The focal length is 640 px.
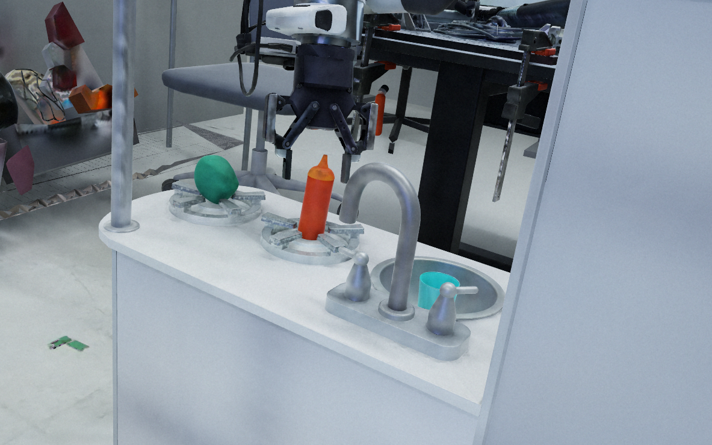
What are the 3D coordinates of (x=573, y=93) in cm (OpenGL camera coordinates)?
(16.0, 9.5, -47.0)

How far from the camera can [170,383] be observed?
0.803 meters

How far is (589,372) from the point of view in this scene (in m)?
0.516

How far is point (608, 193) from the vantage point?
47.4cm

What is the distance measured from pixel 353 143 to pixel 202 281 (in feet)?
0.838

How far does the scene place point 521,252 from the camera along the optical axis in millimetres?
508

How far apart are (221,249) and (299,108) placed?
0.201 metres

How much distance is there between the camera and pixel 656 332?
0.481 metres

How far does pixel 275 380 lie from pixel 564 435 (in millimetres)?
309

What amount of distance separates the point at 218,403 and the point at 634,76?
1.884ft

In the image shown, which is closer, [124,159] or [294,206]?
[124,159]

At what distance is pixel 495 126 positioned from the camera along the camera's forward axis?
141.1 centimetres

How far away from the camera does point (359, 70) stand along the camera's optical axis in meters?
1.020

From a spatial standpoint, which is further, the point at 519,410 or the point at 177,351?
the point at 177,351

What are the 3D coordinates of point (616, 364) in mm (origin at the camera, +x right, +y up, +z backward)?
(204, -111, -503)

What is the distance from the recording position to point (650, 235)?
0.466 m

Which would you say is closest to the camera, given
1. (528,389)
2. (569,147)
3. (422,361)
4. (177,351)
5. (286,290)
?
(569,147)
